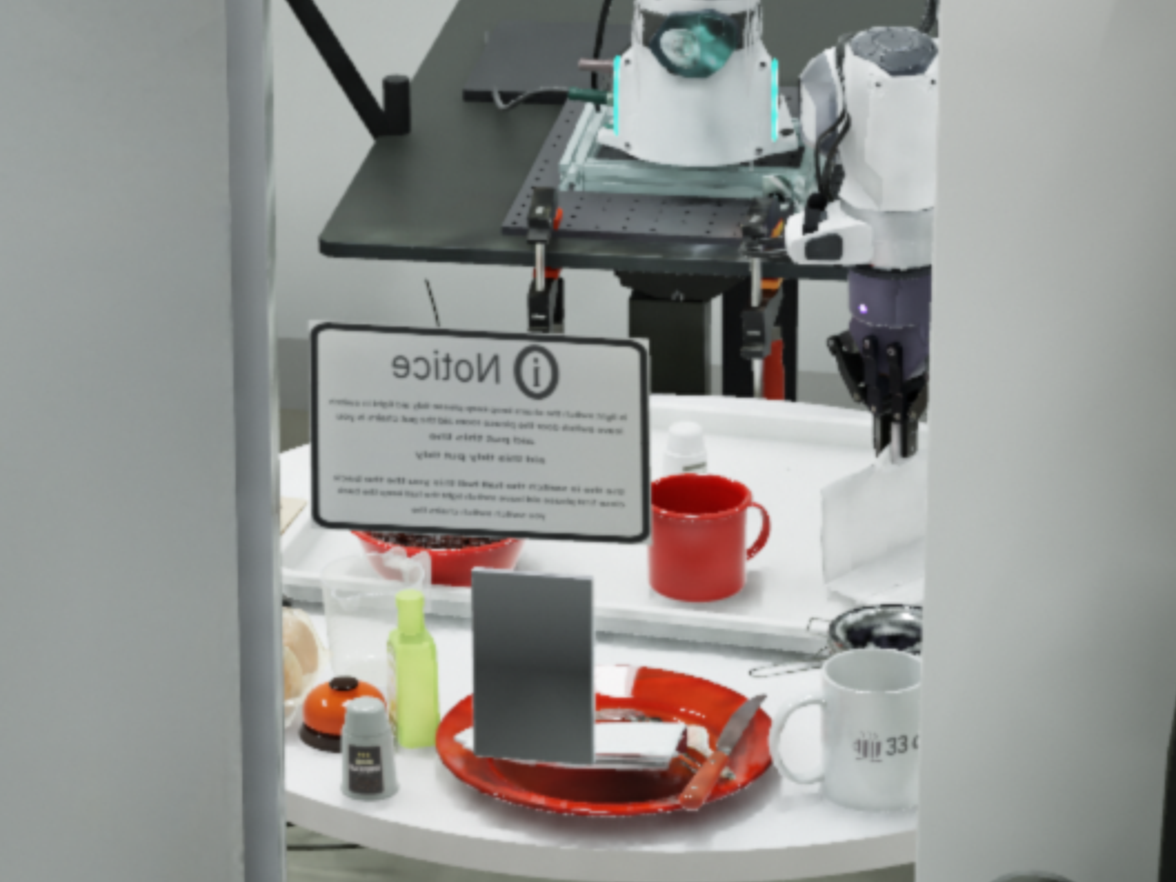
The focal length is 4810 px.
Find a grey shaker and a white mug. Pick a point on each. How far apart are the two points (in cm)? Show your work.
Grey shaker: pixel (374, 732), depth ≈ 356.9 cm
White mug: pixel (861, 680), depth ≈ 359.7 cm
Offset across the image ≈ 36.5 cm
Depth offset = 359.7 - 356.9 = 2.8 cm
Straight-line distance = √(offset across the image² + depth offset²) = √(36.5² + 2.8²) = 36.6 cm
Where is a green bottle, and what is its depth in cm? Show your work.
Pixel: (412, 654)
Edge pixels: (413, 588), (413, 748)
Span in the image = 748 - 588 = 160 px
Actual span ≈ 12.4 cm
Depth = focal length × actual span / span in the image = 4810 × 12.4 / 160 = 372.8 cm
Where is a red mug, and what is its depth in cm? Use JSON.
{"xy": [688, 560], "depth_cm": 388.2}
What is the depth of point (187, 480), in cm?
274.5
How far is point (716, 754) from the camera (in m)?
3.572
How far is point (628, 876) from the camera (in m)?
3.505
